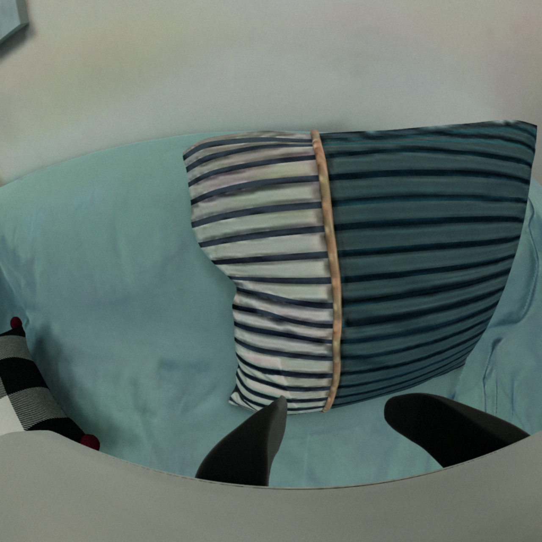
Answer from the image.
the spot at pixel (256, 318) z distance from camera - 33.1 centimetres.
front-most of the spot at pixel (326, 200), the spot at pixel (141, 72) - The spot at pixel (326, 200).
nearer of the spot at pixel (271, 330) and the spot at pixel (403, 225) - The spot at pixel (403, 225).
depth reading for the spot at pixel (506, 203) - 22.5 centimetres.
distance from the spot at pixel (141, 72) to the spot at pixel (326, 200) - 54.9 centimetres.
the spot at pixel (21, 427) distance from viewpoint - 22.2 centimetres.
